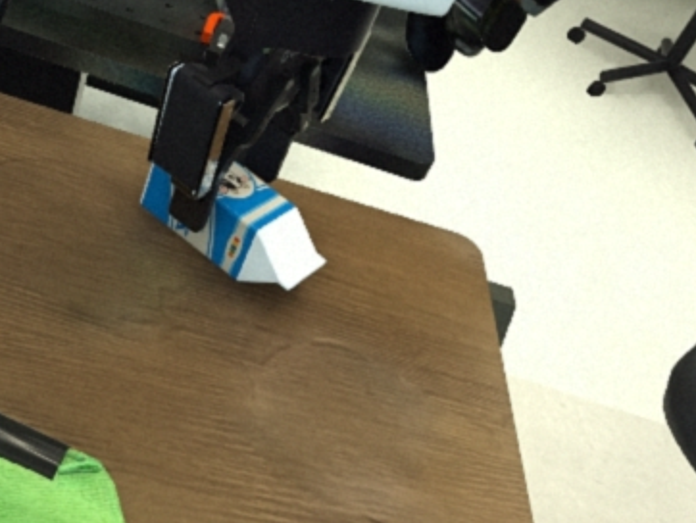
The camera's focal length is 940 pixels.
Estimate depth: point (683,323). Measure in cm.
207.8 centimeters
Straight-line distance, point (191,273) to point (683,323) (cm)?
176.6 centimeters
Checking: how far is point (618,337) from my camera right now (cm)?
194.2 centimeters
